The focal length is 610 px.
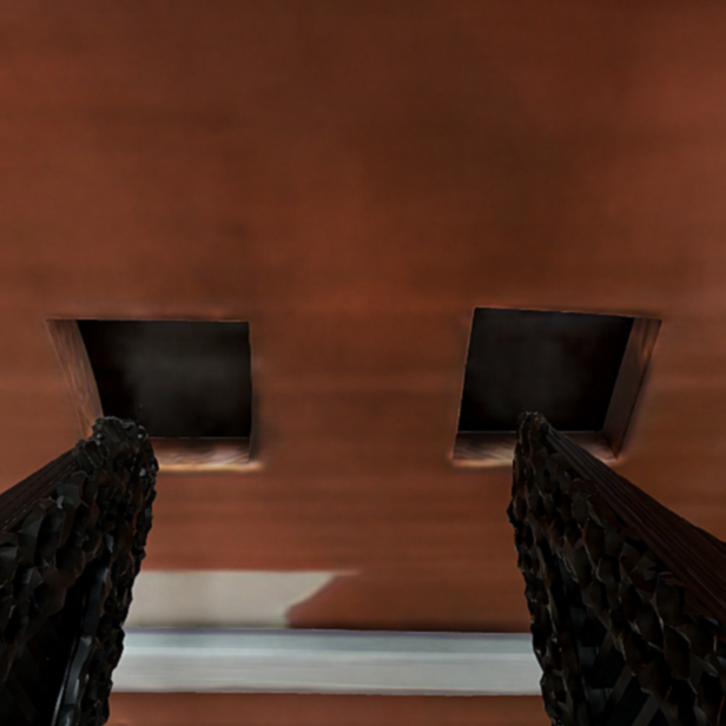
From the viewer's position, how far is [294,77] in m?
0.08

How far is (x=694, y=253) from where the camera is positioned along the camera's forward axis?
9.8 centimetres

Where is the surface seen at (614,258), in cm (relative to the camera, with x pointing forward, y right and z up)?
(9.8, 4.0, 1.7)

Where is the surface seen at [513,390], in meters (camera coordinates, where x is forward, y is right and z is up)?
(0.145, 0.036, -0.007)

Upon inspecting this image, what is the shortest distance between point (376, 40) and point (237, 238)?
0.04 metres

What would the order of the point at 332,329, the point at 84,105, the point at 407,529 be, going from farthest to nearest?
the point at 407,529, the point at 332,329, the point at 84,105

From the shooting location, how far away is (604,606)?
7.0cm

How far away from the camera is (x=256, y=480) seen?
126 mm

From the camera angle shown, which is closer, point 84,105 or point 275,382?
point 84,105

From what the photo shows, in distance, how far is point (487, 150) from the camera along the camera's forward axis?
0.289ft

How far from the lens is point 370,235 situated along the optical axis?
95 millimetres

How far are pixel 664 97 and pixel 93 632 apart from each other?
4.19 inches

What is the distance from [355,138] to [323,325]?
0.03 m

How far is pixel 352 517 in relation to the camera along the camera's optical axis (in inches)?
5.25

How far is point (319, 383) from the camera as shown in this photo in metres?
0.11

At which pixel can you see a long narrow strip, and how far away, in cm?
(457, 670), 15.6 cm

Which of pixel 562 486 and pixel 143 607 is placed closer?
pixel 562 486

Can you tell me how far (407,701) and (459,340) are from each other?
12.7cm
